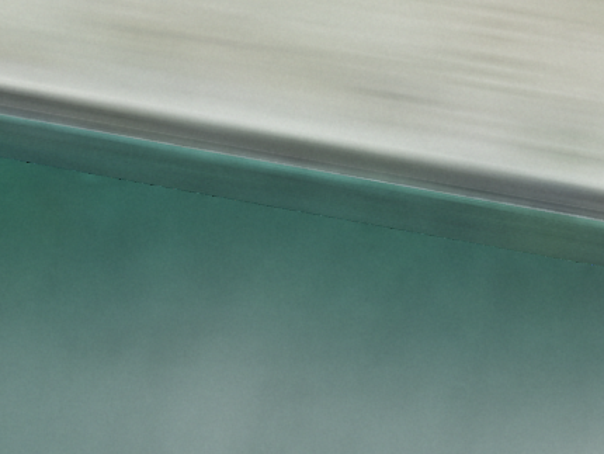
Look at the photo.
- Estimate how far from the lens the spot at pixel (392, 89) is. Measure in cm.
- The depth is 23.3 centimeters.
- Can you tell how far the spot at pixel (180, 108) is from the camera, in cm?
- The depth is 23.7 centimeters.
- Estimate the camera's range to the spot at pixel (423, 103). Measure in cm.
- Roughly 23.3 centimeters.
